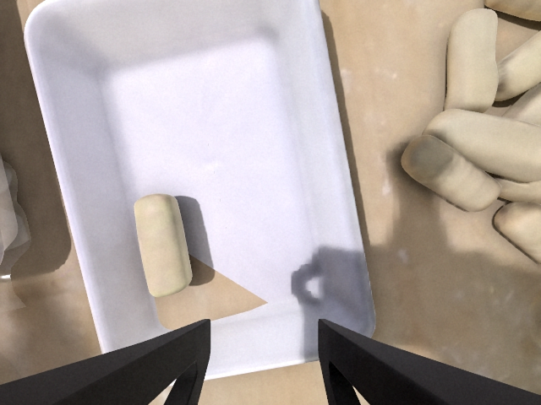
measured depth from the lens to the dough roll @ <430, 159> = 5.0 inches
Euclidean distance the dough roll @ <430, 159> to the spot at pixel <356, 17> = 4.6 inches
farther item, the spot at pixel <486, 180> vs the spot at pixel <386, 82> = the spot at pixel <386, 82>
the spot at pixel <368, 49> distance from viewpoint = 5.8 inches
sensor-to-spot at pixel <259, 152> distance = 5.7 inches
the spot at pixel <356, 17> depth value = 5.8 inches
